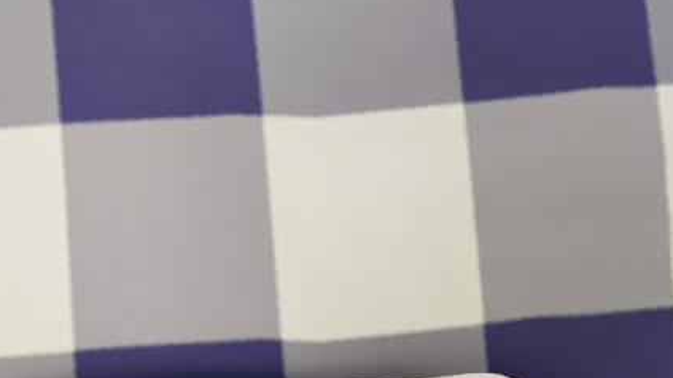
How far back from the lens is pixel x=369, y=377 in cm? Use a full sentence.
Relative to the camera, pixel x=369, y=377 sits at a depth of 20.6 cm.
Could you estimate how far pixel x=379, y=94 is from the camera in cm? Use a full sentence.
The estimated depth of pixel x=379, y=94 from the camera is 20.5 cm.
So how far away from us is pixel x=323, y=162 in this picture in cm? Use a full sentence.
The distance between the lens and pixel x=323, y=162 is 20.5 cm.
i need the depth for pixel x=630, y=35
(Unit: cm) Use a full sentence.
The camera sees pixel x=630, y=35 at a depth of 20.9 cm.
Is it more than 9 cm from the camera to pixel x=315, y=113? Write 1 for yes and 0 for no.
1
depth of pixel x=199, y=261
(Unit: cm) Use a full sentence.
From where the picture was taken, pixel x=199, y=261 is about 20.3 cm away.
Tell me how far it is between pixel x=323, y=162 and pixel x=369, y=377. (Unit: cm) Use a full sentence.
As the crow flies, pixel x=323, y=162 to pixel x=369, y=377 is 4.2 cm.
